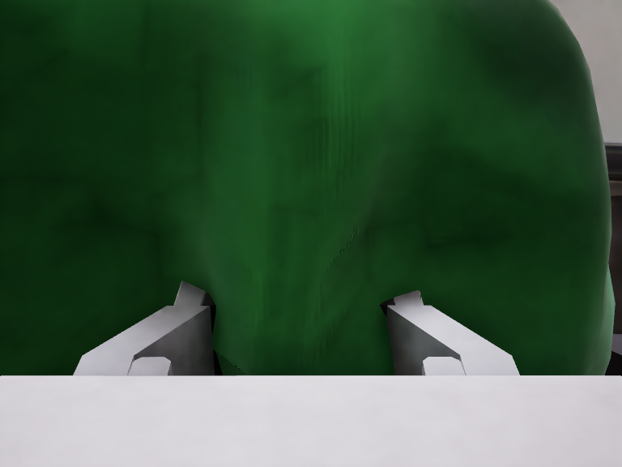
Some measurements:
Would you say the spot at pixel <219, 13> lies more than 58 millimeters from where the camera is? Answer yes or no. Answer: Yes.
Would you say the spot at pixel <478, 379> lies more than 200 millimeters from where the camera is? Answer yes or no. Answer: No.
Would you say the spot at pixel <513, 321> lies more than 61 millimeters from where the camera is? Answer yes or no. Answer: Yes.
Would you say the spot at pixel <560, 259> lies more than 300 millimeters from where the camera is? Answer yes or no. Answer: No.
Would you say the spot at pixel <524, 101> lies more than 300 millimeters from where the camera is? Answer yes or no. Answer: No.
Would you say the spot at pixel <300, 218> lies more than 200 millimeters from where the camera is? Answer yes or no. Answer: No.
